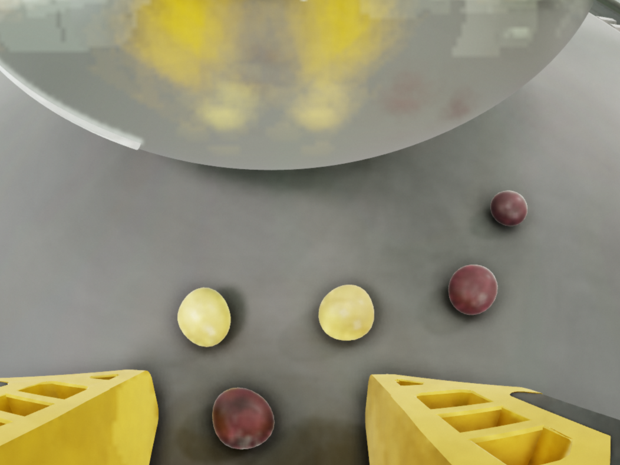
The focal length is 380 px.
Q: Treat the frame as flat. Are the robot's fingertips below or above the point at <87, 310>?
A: below
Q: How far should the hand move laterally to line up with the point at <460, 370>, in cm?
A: right by 5.4 cm
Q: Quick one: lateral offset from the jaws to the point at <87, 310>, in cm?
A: left by 5.5 cm
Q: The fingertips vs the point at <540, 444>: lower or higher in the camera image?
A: higher
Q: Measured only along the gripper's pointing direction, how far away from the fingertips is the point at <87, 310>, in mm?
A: 23 mm
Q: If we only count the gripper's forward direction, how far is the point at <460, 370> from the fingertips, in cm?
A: 1.0 cm
